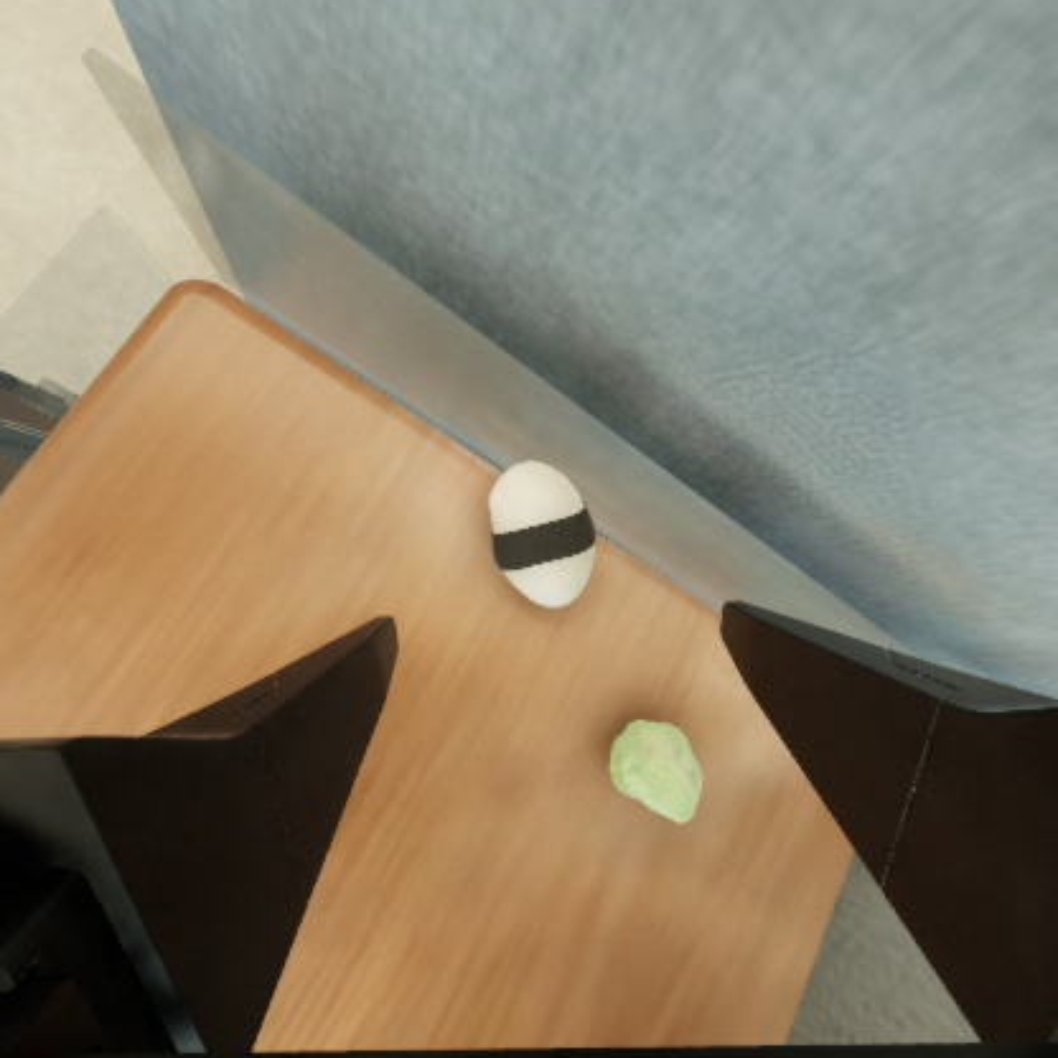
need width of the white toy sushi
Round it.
2 inches.

